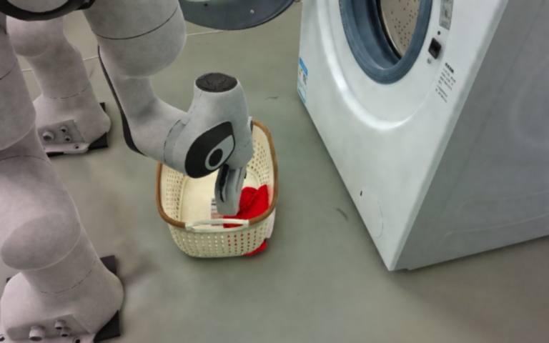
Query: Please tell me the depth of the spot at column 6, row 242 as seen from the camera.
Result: roughly 0.525m
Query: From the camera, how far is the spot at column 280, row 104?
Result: roughly 1.282m
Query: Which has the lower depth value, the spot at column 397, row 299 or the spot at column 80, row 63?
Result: the spot at column 397, row 299
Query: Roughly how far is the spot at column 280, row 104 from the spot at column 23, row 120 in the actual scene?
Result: roughly 0.831m
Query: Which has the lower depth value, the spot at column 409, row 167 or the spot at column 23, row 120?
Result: the spot at column 23, row 120
